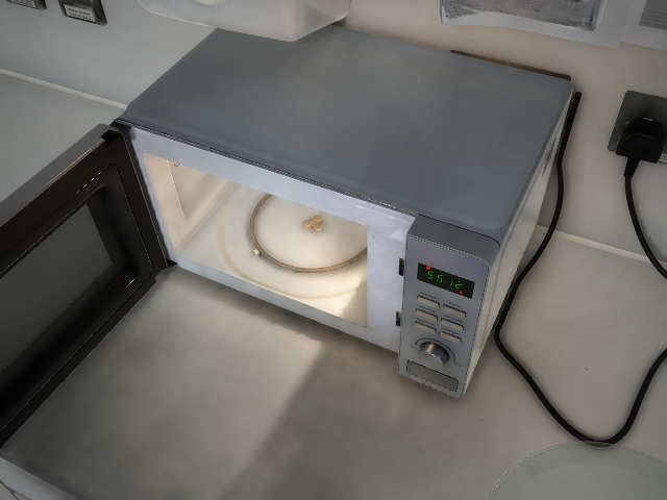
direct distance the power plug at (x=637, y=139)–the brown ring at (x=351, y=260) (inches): 14.4
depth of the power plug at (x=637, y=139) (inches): 29.8
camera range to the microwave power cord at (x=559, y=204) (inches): 34.3
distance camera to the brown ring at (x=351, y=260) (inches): 34.0
